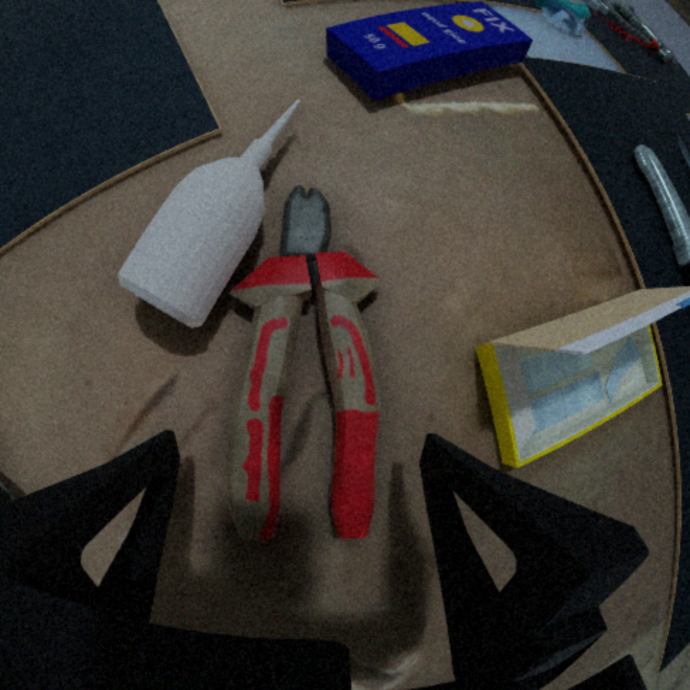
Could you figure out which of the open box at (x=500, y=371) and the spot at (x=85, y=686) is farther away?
the open box at (x=500, y=371)
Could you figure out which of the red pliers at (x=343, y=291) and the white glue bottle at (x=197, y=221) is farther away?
the red pliers
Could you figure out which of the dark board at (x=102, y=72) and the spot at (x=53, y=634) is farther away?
the dark board at (x=102, y=72)
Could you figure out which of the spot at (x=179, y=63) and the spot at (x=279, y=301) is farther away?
the spot at (x=179, y=63)
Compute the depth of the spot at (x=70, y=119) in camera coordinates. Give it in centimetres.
about 15.0 centimetres
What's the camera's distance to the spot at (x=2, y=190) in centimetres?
about 13.9 centimetres
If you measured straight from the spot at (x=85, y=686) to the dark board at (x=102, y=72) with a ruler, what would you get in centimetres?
about 28.8 centimetres
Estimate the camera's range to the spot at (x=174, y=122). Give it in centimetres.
about 15.6 centimetres
